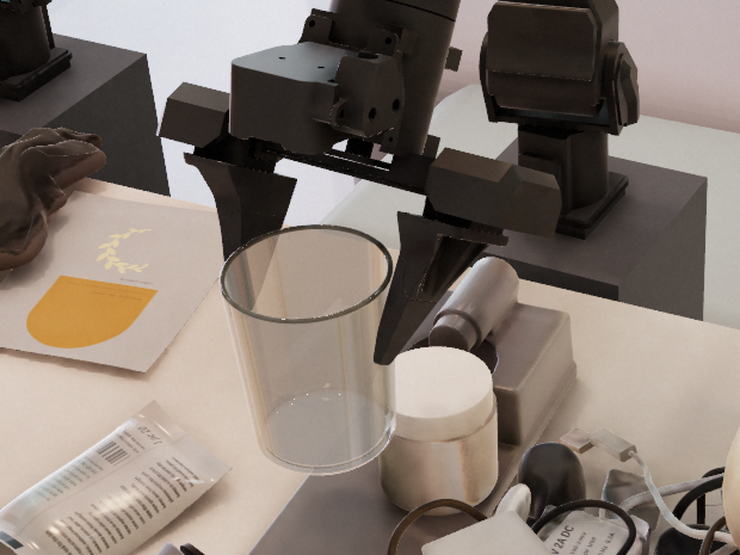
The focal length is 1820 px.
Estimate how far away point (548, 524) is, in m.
0.863
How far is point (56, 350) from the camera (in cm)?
106.7
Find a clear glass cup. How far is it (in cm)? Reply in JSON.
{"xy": [343, 413], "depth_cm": 82.3}
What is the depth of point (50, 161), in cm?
119.0
